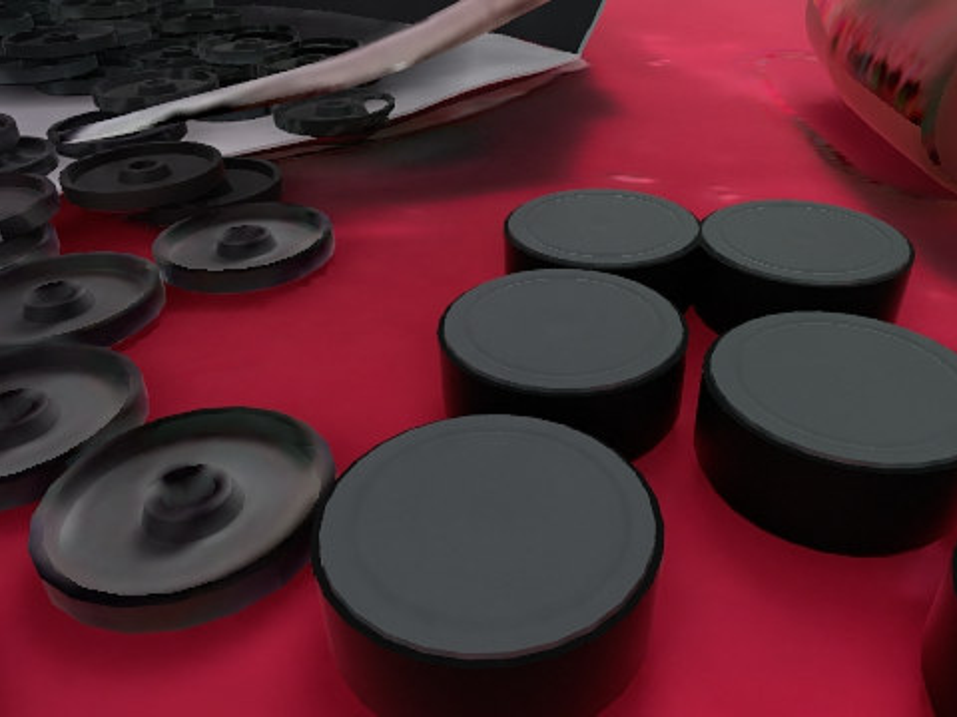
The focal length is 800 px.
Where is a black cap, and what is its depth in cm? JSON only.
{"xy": [517, 562], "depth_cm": 7.4}
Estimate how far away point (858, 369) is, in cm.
10.0
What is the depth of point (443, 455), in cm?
8.7
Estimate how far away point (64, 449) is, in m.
0.107
